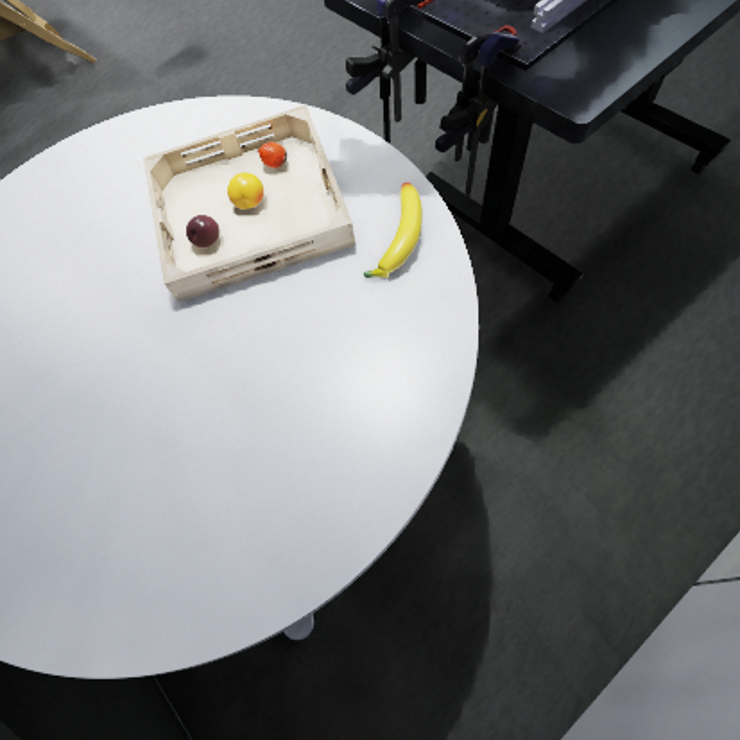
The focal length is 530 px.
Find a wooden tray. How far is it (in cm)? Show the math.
Position in the image: (312, 210)
Opposite edges: (156, 231), (332, 174)
Size in pixels = sqrt((332 - 156)**2 + (231 - 174)**2) = 185 px
True size ~ 30.3 cm
Distance from the camera = focal length * true size / size in pixels = 530 * 30.3 / 185 = 86.8 cm
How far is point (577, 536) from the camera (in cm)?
130.2
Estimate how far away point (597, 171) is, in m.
1.754
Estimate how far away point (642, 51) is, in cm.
84.6
